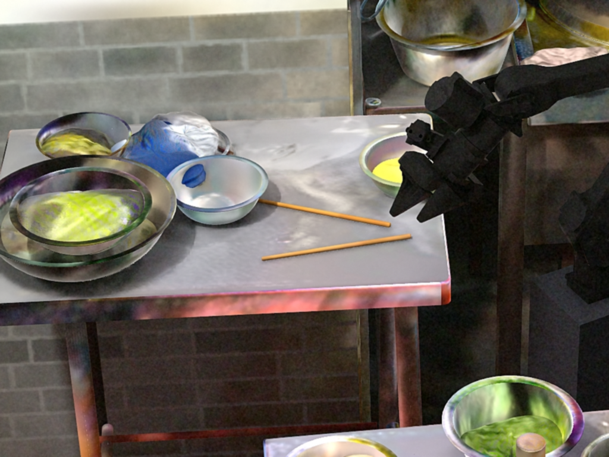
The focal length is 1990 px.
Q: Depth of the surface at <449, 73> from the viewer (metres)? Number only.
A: 3.57
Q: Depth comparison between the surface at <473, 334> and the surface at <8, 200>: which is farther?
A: surface at <473, 334>
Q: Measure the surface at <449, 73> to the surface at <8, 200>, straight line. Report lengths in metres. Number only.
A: 0.85
